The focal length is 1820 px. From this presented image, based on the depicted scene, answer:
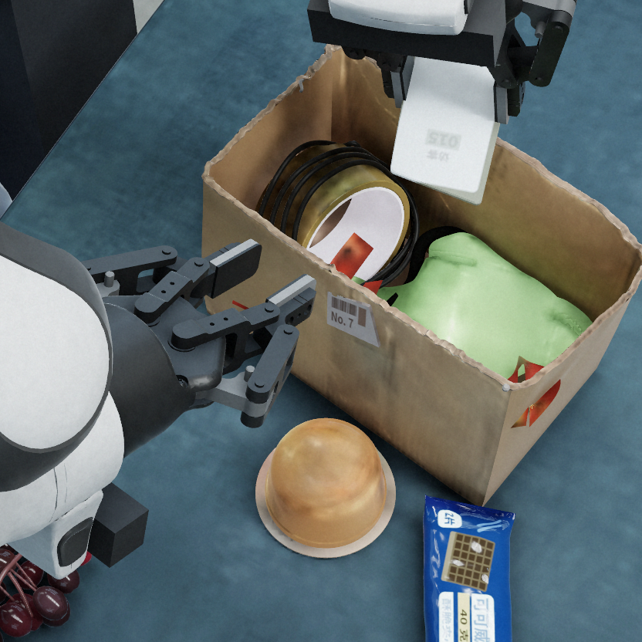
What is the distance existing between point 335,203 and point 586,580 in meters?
0.276

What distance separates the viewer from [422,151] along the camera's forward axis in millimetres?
1019

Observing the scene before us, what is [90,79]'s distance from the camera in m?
1.514

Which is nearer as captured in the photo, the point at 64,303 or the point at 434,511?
the point at 64,303

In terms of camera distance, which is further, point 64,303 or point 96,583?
point 96,583

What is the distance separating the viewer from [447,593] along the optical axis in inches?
41.97

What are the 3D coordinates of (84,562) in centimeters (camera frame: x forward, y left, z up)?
(109.1, 14.2, -14.6)

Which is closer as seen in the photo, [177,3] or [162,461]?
[162,461]

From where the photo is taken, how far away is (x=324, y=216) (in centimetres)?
110.5

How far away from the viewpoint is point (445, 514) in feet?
3.598

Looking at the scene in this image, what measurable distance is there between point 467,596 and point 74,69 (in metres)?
0.621

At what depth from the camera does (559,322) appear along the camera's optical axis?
1126 mm

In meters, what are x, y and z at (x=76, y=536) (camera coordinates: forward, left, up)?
(0.899, 0.121, -0.107)

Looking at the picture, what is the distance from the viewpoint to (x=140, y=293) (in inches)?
38.64

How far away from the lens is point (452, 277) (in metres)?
1.135

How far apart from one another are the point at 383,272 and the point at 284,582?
20.7 centimetres

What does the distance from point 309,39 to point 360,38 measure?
445mm
